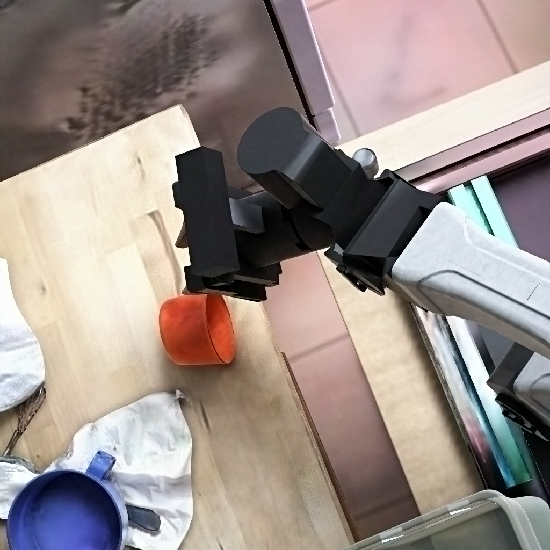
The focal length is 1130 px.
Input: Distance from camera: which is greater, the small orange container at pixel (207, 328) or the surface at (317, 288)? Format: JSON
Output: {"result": "surface at (317, 288)"}
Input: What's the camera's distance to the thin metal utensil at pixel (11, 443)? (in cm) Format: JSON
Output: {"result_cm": 109.6}
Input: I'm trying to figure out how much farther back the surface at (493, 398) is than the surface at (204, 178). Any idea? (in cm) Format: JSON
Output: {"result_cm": 22.9}
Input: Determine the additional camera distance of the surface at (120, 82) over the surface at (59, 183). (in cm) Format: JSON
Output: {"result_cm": 36.4}
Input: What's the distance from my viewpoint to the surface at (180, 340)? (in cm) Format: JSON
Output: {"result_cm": 103.1}
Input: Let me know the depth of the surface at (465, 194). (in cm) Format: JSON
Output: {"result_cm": 108.6}
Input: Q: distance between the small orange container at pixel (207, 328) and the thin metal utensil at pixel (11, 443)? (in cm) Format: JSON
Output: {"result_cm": 23.8}
